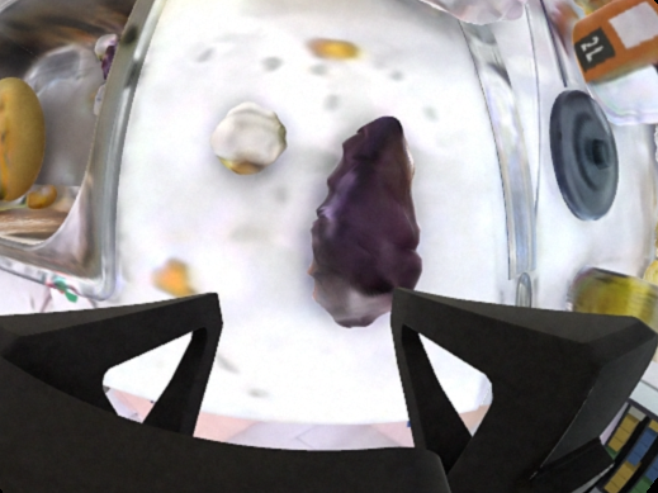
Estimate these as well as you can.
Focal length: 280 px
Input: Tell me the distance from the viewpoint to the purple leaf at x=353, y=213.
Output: Around 147 millimeters.
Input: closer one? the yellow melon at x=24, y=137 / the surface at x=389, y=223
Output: The closer one is the surface at x=389, y=223.
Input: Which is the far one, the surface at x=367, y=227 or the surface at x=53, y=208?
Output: Looks like the surface at x=53, y=208.
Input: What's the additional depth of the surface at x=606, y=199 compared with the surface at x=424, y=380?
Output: Around 133 millimeters deeper.
